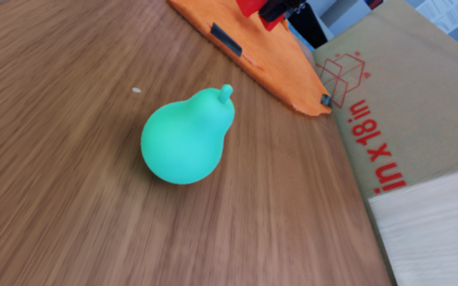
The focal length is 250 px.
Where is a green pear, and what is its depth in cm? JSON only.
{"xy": [181, 132], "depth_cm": 10.5}
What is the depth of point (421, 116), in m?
0.287
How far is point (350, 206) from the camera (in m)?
0.252
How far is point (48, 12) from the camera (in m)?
0.138
